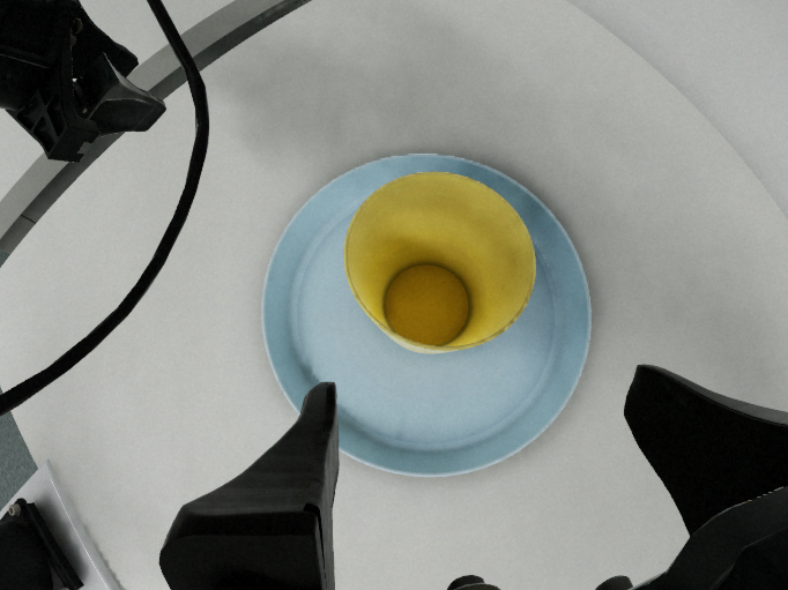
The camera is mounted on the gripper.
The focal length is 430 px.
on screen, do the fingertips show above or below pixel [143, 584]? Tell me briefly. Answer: In the photo, the fingertips are above pixel [143, 584].
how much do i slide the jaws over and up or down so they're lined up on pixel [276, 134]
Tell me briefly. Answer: Shift it 3.6 inches left and 3.4 inches up.
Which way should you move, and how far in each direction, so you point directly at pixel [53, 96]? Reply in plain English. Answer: 6.9 inches left and 4.3 inches up to line up with pixel [53, 96].
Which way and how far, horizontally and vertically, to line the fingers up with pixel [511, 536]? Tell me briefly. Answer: The offset is 1.9 inches right and 5.0 inches down.
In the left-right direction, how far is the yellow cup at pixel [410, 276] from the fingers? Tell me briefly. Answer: Approximately 0.3 inches left.
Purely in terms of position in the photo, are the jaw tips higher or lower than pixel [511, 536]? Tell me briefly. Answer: In the photo, the jaw tips appear higher than pixel [511, 536].
